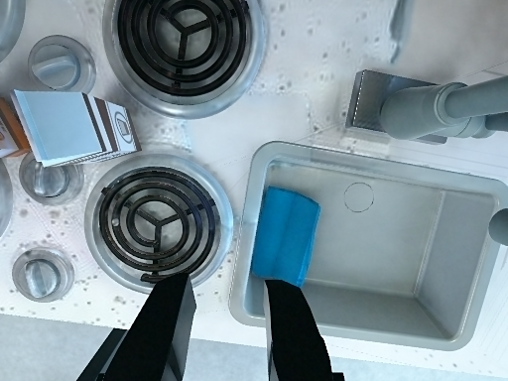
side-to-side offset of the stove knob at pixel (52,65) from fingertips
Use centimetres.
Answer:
14.9 cm left or so.
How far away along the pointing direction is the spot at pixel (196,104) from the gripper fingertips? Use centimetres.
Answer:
Approximately 16.3 cm.
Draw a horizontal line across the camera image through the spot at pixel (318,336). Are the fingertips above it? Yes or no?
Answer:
Yes.
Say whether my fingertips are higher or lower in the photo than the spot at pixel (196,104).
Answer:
The fingertips are lower in the photo.
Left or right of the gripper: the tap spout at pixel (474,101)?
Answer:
I'm going with right.
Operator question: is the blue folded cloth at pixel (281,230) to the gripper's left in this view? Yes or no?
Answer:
no
